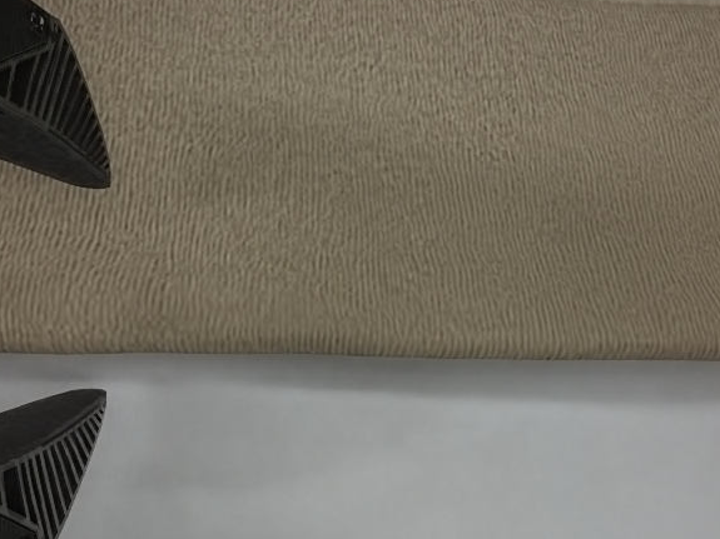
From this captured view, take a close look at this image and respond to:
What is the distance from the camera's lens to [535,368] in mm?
228

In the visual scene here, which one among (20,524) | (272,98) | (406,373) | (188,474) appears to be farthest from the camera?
(272,98)

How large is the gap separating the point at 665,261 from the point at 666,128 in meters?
0.062

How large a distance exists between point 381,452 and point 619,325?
8.8 centimetres

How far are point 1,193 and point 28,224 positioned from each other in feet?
0.047

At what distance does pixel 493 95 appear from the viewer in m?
0.257

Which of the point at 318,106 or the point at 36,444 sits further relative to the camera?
the point at 318,106

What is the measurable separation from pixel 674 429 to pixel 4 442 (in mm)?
203

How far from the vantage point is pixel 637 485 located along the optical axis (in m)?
0.218

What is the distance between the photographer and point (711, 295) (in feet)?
0.748

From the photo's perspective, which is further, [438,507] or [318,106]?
[318,106]

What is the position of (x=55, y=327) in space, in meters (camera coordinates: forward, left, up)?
(0.200, 0.091, -0.017)

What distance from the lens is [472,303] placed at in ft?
0.712

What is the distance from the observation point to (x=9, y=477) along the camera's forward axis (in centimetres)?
13.5

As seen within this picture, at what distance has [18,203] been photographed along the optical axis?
0.217 meters

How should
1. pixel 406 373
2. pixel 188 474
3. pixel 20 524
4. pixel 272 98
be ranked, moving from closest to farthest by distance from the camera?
pixel 20 524
pixel 188 474
pixel 406 373
pixel 272 98

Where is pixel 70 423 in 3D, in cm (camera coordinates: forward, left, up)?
(15.8, 6.9, -3.7)

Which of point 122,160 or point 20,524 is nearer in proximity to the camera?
point 20,524

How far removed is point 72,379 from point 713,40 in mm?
282

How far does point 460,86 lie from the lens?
0.842 feet

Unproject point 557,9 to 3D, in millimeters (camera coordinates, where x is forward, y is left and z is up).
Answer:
(279, -82, 108)

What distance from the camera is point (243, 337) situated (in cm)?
20.5

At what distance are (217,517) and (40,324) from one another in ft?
0.257
